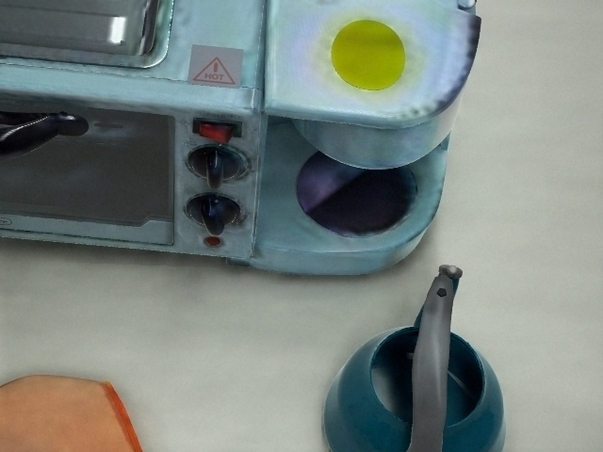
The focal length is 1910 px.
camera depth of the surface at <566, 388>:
4.4 feet
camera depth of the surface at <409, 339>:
4.3 feet
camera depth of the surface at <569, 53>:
4.9 feet
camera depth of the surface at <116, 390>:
4.3 feet
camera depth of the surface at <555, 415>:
4.3 feet
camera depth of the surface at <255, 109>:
3.9 feet
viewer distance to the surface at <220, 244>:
4.3 feet
